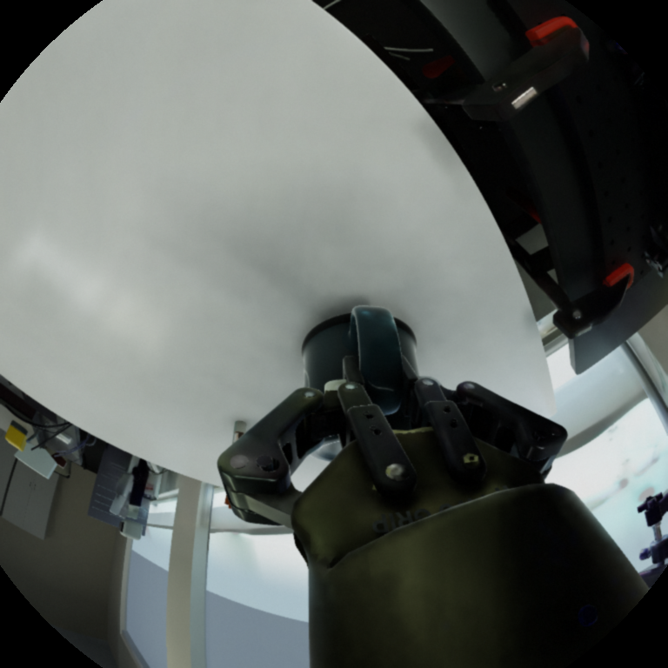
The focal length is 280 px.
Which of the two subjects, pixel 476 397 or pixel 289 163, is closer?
pixel 476 397

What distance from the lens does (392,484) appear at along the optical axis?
67mm

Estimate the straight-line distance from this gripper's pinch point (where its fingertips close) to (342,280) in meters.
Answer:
0.074

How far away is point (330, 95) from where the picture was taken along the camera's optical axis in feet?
0.382

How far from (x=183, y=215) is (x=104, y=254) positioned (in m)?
0.089

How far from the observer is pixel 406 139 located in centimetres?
13.6

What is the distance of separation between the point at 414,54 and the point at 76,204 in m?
1.018

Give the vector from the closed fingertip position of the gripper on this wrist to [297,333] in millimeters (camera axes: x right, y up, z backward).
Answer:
(-56, 23, -72)

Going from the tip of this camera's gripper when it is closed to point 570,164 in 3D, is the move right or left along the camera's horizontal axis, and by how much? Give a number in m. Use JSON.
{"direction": "right", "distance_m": 0.140}

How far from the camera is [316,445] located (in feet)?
0.391

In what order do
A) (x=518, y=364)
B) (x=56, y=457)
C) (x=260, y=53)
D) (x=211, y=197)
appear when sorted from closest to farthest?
(x=260, y=53) < (x=211, y=197) < (x=518, y=364) < (x=56, y=457)

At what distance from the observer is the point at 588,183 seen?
0.120 meters

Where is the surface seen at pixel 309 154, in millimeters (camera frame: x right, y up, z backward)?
(-15, 106, -142)

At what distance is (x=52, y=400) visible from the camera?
13.32 inches

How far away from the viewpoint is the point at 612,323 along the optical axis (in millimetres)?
230

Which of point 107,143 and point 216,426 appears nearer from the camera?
point 107,143

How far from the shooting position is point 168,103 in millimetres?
106

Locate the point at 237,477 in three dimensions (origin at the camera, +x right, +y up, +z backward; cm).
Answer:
(-2.9, -4.3, -7.2)

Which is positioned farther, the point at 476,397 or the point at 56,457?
the point at 56,457

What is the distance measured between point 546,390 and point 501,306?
258 millimetres

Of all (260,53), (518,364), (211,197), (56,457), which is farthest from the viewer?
(56,457)

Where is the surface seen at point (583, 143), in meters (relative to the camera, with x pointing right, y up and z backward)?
(0.159, 0.121, -0.097)

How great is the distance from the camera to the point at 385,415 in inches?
6.34

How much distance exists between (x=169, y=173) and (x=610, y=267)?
0.361 m

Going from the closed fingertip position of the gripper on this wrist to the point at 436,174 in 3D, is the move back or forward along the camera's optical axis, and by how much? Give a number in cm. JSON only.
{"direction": "back", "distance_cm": 2.1}

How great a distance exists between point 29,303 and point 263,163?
1.084 feet

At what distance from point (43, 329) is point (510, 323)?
54.7cm
